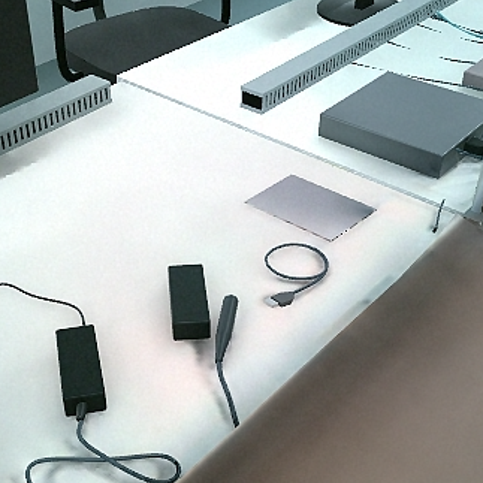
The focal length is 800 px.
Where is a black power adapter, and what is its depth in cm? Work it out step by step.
Position in the image: (195, 295)
Edge pixels: (170, 303), (207, 300)
Apparent size = sqrt((207 - 170)^2 + (303 - 300)^2) = 37 px
Actual size: about 4.4 cm
Depth = focal length * actual size / apparent size = 800 * 4.4 / 37 = 95.1 cm
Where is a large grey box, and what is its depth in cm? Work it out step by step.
Position in the image: (411, 127)
Edge pixels: (338, 102), (466, 140)
Apparent size = sqrt((466 - 338)^2 + (140 - 102)^2) = 134 px
Actual size: about 22.0 cm
Depth = focal length * actual size / apparent size = 800 * 22.0 / 134 = 131.3 cm
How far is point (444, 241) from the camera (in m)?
1.053
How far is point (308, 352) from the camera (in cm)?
91.5
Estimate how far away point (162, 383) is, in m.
0.877
